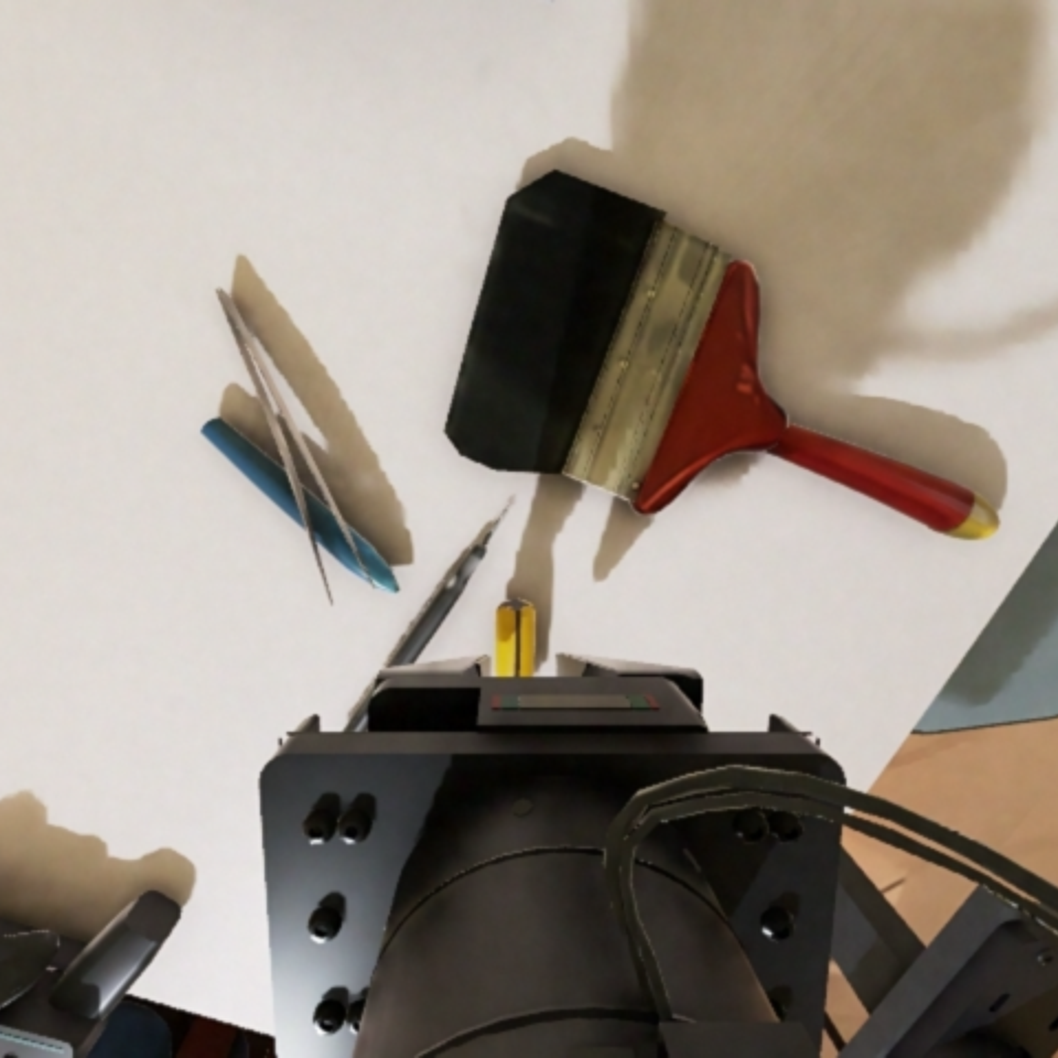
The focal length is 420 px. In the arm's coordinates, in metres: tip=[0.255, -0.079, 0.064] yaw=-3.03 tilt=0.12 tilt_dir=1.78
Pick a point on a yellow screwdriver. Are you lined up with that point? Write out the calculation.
Yellow screwdriver: at (510, 651)
Where the gripper would land: (522, 662)
Error right in the picture ≈ -0.005 m
Error up in the picture ≈ 0.006 m
Picture right, in the arm's axes = (cos(yaw), sin(yaw)) = (cos(-3.03), sin(-3.03)) = (-0.994, -0.111)
Picture up, in the arm's axes = (-sin(yaw), cos(yaw)) = (0.111, -0.994)
Move = error right × picture right + error up × picture up = -0.005 × (-0.994, -0.111) + 0.006 × (0.111, -0.994) = (0.006, -0.005) m
Goal = tip + move = (0.255, -0.079) + (0.006, -0.005) = (0.261, -0.084) m
Distance to move = √(0.006² + (-0.005)²) = 0.008 m
Lined up (within 0.02 m)? 0.008 < 0.02, so yes
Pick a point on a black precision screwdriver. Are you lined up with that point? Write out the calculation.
Black precision screwdriver: at (441, 611)
Where the gripper would land: (522, 662)
Error right in the picture ≈ -0.035 m
Error up in the picture ≈ 0.021 m
Picture right, in the arm's axes = (cos(yaw), sin(yaw)) = (cos(-3.03), sin(-3.03)) = (-0.994, -0.111)
Picture up, in the arm's axes = (-sin(yaw), cos(yaw)) = (0.111, -0.994)
Move = error right × picture right + error up × picture up = -0.035 × (-0.994, -0.111) + 0.021 × (0.111, -0.994) = (0.037, -0.017) m
Goal = tip + move = (0.255, -0.079) + (0.037, -0.017) = (0.292, -0.096) m
Distance to move = √(0.037² + (-0.017)²) = 0.041 m
Lined up (within 0.02 m)? 0.041 ≥ 0.02, so no
